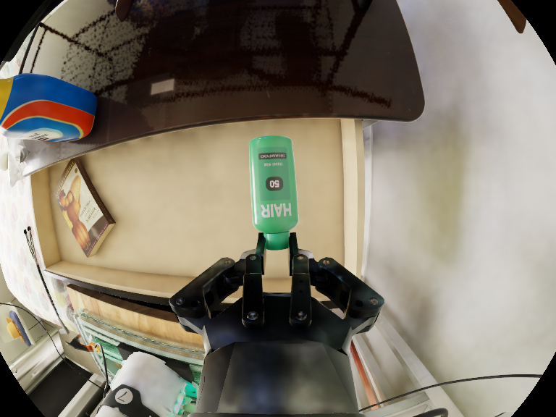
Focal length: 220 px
Report the depth value at the blue spray bottle seen at <66, 121>. (in cm)
15.7
Report the depth value at the book seen at <90, 222>. (in cm)
33.9
Report the depth value at the spot at <374, 245>. (in cm)
89.3
